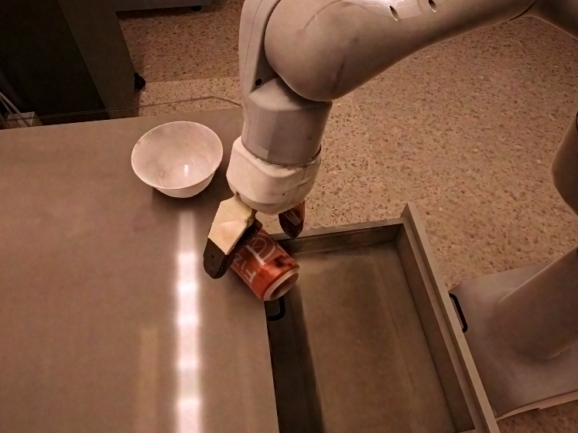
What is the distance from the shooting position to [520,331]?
0.987 m

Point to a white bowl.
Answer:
(172,155)

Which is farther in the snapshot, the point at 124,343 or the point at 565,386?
the point at 565,386

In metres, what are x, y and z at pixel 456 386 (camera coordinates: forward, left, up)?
(0.859, -0.354, -0.358)

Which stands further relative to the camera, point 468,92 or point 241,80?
point 468,92

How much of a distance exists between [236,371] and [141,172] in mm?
292

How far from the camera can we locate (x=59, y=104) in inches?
56.56

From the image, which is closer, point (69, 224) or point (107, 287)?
point (107, 287)

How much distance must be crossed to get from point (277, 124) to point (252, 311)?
0.259 m

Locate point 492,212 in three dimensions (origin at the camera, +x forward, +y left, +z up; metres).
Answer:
(1.671, -0.834, 0.017)

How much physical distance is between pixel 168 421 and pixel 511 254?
149.6 centimetres

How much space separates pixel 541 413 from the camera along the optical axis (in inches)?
49.60

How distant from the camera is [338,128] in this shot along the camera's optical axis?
1907mm

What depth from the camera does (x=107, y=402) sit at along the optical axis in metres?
0.455

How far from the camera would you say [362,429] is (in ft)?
2.901

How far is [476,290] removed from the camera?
46.52 inches

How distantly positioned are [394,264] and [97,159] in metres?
0.777

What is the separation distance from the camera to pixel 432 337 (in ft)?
3.140
